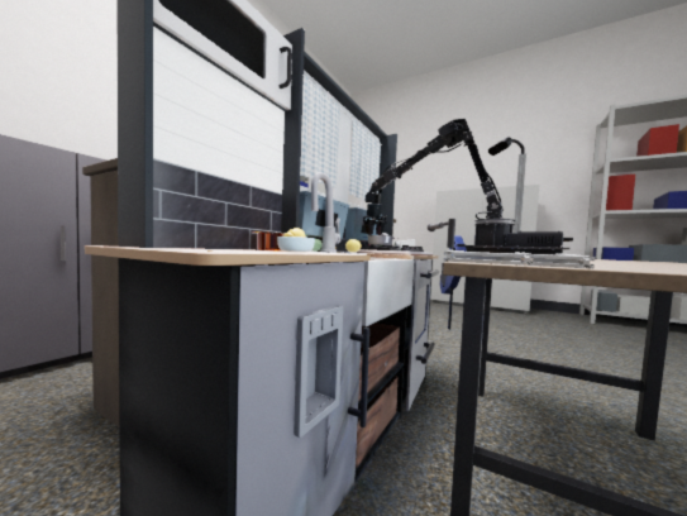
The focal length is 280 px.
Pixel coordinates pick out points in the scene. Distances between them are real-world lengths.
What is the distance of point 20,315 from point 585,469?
74.42 inches

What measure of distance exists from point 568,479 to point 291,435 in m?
0.490

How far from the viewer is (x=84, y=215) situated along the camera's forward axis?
3.963ft

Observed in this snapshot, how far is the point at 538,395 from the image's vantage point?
1.106m

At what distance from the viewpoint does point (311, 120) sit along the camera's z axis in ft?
2.760

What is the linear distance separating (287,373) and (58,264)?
1305 mm

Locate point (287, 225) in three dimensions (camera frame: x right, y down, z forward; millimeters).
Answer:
(-138, -77, 708)

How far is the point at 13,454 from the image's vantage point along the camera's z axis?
683mm

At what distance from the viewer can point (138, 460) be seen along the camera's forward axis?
0.426 metres

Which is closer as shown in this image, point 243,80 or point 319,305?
point 319,305

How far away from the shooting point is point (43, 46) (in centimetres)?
142.8

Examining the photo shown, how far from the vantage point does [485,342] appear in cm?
106.6

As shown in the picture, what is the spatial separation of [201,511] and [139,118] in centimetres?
53.5

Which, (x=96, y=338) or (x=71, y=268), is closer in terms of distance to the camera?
(x=96, y=338)

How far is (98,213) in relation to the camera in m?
0.845

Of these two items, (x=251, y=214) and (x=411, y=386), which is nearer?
(x=251, y=214)

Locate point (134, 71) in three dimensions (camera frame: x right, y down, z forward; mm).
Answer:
(-300, -266, 416)
